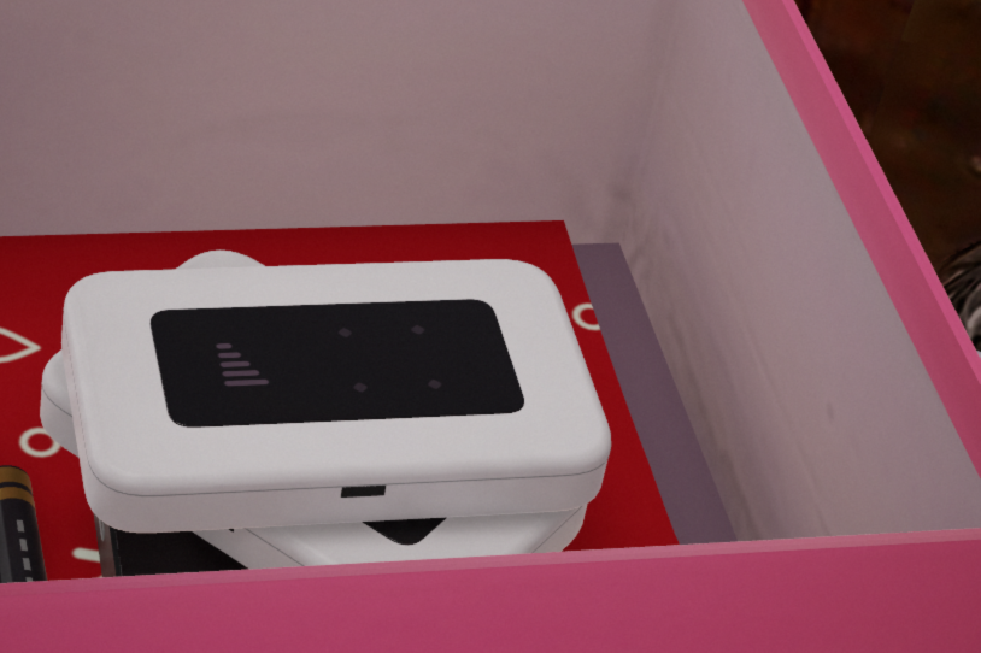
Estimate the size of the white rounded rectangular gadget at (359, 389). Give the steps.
Physical size ~ 9.6 cm
Edges: (71, 405), (590, 378)
Size in the image = sqrt((590 - 71)**2 + (405 - 378)**2) = 520 px
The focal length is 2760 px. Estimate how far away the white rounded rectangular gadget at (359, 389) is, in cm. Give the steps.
Depth = focal length * physical size / size in the image = 2760 * 9.6 / 520 = 51.0 cm
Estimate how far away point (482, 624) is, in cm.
41.6
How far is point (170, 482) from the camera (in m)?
0.479
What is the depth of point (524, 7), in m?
0.584
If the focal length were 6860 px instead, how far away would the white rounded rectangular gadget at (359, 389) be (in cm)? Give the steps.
Depth = focal length * physical size / size in the image = 6860 * 9.6 / 520 = 126.6 cm
